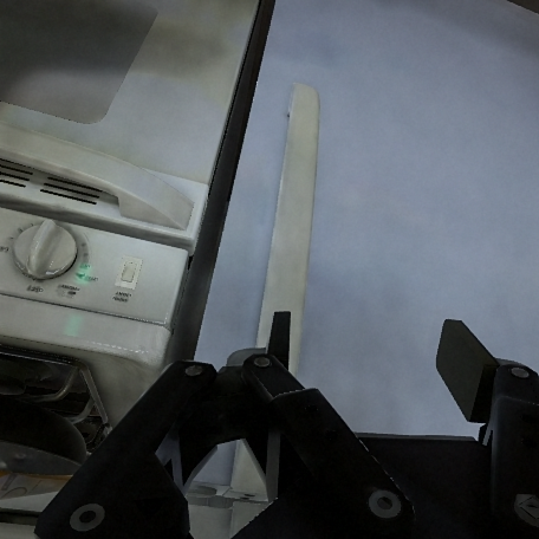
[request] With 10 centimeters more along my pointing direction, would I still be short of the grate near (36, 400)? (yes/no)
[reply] Yes.
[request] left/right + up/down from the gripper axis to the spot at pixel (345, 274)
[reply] Right by 1.6 centimeters, then down by 4.0 centimeters.
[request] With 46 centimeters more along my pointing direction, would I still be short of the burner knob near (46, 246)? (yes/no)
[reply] No.
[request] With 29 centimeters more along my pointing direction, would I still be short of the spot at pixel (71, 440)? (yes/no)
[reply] No.
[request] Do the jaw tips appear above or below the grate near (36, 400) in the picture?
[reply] Above.
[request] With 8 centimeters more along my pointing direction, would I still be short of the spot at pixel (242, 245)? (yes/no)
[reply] Yes.
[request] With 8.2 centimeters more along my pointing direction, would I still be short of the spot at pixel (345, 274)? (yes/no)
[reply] Yes.
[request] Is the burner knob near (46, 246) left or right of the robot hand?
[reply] Left.
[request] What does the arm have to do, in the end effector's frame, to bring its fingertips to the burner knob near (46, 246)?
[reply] Left by 23.9 centimeters, then down by 1.7 centimeters, then forward by 20.2 centimeters.
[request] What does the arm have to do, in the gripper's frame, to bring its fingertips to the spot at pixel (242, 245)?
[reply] Left by 7.0 centimeters, then down by 1.3 centimeters, then forward by 18.7 centimeters.
